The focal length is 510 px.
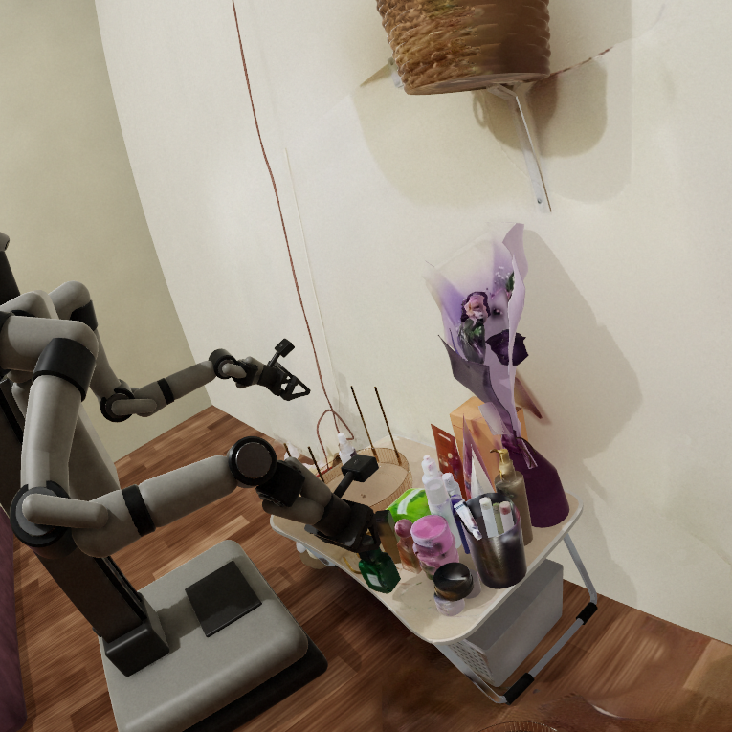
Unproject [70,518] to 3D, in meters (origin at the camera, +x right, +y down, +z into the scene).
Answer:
(-0.346, 0.170, 0.502)

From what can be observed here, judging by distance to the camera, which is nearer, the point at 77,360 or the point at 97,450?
the point at 77,360

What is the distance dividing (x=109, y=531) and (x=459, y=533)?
579 mm

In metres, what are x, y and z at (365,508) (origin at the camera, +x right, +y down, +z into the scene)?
(-0.003, 0.203, 0.705)

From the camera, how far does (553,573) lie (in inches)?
36.83

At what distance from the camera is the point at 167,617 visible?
3.417 ft

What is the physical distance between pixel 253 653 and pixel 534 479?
65.1 cm

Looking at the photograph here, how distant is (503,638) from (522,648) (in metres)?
0.112

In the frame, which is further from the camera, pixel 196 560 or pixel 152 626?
pixel 196 560

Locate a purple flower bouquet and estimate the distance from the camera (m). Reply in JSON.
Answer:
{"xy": [489, 280], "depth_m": 0.863}

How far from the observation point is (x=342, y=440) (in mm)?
1140

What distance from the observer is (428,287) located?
99.0 centimetres

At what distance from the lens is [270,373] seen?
4.301 feet

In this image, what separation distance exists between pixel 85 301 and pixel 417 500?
2.612ft

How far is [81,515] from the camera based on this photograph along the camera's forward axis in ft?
1.666

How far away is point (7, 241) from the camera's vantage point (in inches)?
30.35

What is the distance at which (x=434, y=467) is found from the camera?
957 millimetres
